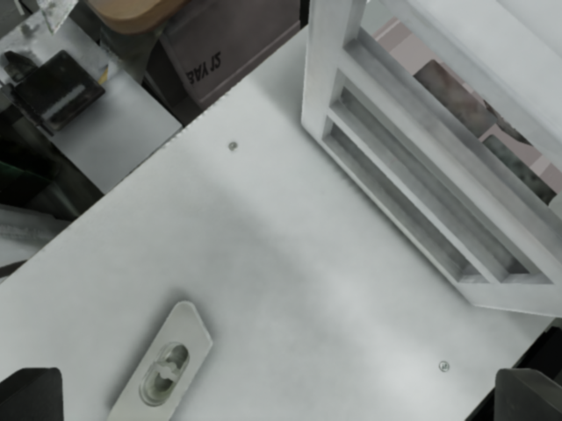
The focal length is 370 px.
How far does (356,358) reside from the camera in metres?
0.260

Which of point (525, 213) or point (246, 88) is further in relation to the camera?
point (246, 88)

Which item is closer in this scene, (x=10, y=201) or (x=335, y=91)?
(x=335, y=91)

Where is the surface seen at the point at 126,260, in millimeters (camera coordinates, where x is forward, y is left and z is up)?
(276, 114, -37)

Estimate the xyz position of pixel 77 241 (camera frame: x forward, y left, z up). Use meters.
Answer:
(0.280, 0.151, -0.023)

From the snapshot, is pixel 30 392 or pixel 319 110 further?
pixel 319 110

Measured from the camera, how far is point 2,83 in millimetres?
791

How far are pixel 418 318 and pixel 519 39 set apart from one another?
0.203 m

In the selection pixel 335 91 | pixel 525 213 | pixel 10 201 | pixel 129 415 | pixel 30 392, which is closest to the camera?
pixel 30 392

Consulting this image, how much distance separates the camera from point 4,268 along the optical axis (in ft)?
2.611

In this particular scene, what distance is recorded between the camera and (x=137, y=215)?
0.282 metres

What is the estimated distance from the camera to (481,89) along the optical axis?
11.8 cm

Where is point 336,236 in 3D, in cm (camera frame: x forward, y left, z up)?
(27.6, -4.2, -1.9)

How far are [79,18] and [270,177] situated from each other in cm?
112.9

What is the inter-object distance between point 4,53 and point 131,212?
769mm

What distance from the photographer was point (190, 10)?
82.1 cm

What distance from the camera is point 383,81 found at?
0.539 ft

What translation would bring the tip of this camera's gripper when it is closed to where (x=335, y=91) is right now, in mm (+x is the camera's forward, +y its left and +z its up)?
(125, -31, 108)

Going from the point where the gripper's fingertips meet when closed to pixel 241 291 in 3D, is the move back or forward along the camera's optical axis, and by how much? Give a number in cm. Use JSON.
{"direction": "forward", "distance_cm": 18.5}

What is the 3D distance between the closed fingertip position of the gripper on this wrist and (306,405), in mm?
196

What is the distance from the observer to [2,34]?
0.980 m

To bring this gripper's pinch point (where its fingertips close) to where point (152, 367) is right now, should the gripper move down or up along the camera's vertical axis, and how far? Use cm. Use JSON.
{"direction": "down", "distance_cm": 6.5}

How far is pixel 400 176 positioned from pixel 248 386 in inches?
6.92

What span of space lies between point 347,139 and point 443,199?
93 mm

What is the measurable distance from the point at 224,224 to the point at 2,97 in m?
1.197

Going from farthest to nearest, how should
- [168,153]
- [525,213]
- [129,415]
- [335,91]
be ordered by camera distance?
[168,153], [129,415], [335,91], [525,213]

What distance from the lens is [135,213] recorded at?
0.283 meters
